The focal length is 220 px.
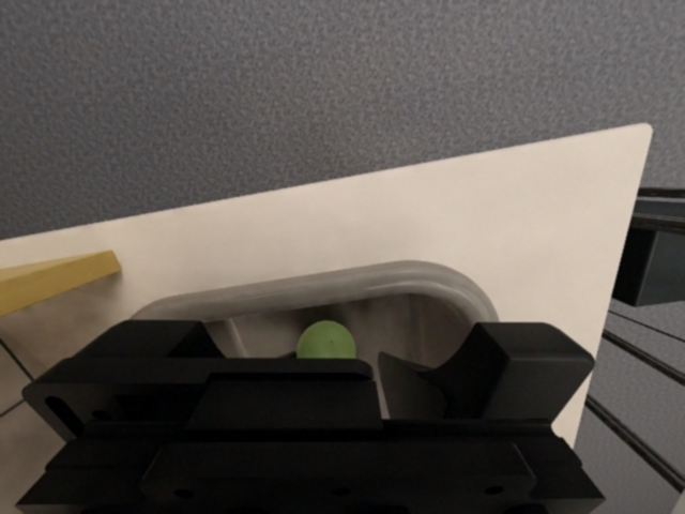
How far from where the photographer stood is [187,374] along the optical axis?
3.7 cm

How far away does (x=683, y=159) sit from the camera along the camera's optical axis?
0.65m

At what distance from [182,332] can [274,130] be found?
728mm

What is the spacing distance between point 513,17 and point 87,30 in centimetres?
110.8

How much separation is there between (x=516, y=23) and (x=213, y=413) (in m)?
0.94

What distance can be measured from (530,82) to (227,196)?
94.0cm

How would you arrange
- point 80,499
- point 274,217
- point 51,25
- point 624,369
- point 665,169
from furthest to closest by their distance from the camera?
point 624,369, point 665,169, point 51,25, point 274,217, point 80,499

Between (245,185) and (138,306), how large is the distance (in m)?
0.68

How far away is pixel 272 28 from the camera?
563mm

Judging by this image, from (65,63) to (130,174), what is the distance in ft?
0.97

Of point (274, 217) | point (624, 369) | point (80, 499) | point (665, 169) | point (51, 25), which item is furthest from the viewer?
point (624, 369)

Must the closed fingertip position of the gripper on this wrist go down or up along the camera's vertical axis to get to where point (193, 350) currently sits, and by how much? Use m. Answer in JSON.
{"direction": "up", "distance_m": 0.049}

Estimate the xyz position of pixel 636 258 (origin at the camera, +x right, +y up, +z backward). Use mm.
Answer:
(552, -3, -406)

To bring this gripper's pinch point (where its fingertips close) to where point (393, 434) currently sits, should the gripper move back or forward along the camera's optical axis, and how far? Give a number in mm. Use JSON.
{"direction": "back", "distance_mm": 116}

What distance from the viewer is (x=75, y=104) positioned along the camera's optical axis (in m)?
0.62

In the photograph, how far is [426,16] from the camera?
1.812 feet

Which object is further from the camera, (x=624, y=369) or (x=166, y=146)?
(x=624, y=369)

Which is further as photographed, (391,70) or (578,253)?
(391,70)

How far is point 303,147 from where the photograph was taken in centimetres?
65.2

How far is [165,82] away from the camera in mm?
604

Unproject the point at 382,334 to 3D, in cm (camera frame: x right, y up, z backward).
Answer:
(3.3, -6.3, -17.6)

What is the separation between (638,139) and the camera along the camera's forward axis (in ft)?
0.24

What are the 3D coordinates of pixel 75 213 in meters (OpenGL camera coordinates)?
(-0.896, 0.145, -0.725)

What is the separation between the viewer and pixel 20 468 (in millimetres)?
103

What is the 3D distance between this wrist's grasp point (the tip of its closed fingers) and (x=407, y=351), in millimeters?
65

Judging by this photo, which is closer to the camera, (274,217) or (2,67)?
(274,217)

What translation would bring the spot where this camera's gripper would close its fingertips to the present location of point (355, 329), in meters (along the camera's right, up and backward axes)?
(0.014, 0.012, -0.021)
